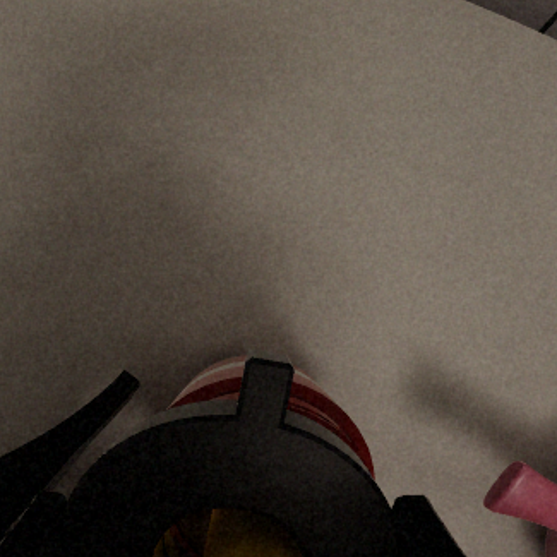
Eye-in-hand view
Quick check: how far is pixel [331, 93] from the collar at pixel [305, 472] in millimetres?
~188mm.
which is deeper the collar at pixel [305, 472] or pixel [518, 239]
Pixel [518, 239].
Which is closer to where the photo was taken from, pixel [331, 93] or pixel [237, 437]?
Pixel [237, 437].
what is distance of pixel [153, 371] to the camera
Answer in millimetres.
~231mm.
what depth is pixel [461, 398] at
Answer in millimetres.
~237mm.
